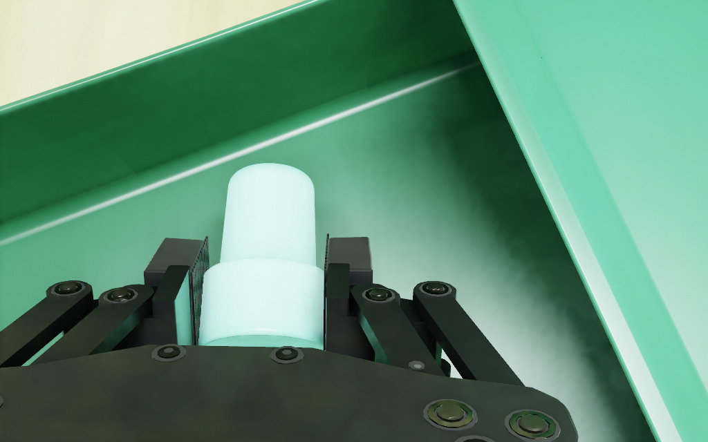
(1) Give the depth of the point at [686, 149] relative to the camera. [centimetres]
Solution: The point at [686, 149] sits about 14.7 cm away.
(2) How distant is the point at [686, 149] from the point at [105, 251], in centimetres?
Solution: That's roughly 14.2 cm.
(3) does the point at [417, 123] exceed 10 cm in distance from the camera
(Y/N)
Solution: Y
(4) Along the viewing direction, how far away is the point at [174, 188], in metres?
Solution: 0.219 m or so.
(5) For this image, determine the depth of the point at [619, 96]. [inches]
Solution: The camera is 5.9 in from the point at [619, 96].
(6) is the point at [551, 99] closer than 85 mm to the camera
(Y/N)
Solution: N
